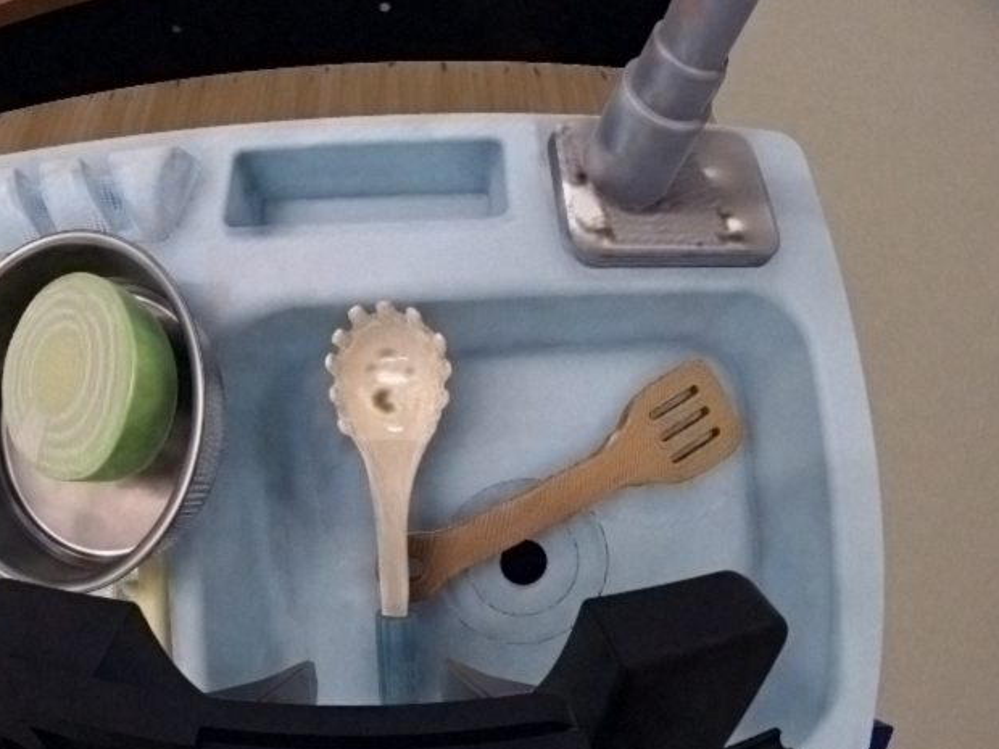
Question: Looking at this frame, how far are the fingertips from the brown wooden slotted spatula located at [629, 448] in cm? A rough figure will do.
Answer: 12 centimeters

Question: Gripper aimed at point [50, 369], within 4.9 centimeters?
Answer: Nope

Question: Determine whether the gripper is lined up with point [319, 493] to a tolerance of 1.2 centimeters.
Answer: Nope

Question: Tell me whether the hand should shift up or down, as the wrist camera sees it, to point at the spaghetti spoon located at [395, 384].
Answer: Up

